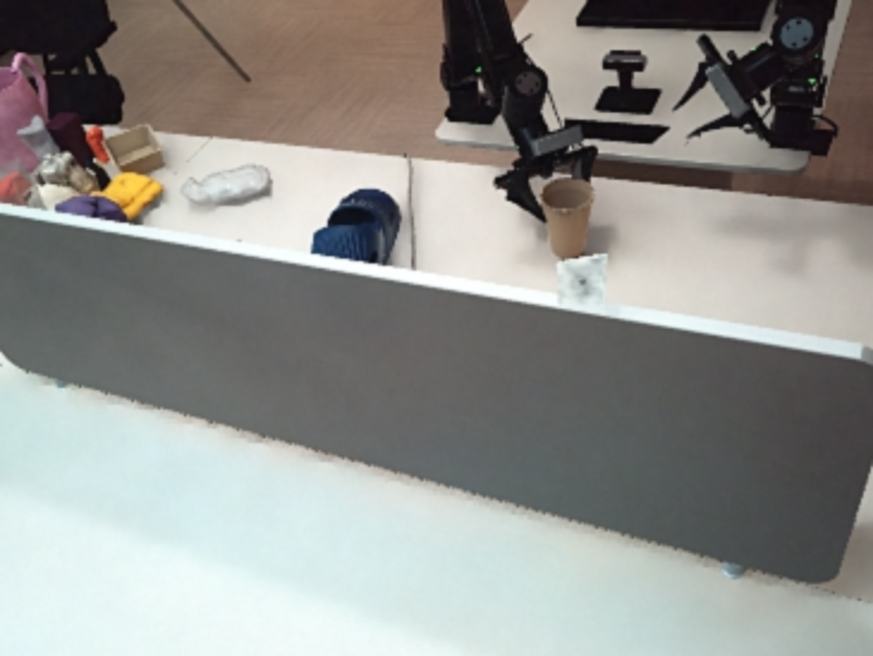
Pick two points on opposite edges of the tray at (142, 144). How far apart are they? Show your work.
Actual span ~ 11.0 cm
Edge pixels: (110, 162), (159, 142)
Span in pixels = sqrt((159 - 110)**2 + (162 - 142)**2) = 53 px
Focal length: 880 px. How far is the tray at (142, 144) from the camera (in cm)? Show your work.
Distance from the camera = focal length * actual span / span in pixels = 880 * 11.0 / 53 = 182.6 cm
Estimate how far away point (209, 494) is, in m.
1.172
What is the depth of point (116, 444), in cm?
127.0
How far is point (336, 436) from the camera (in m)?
1.122
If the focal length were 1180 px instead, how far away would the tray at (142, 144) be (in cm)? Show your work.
Distance from the camera = focal length * actual span / span in pixels = 1180 * 11.0 / 53 = 244.9 cm
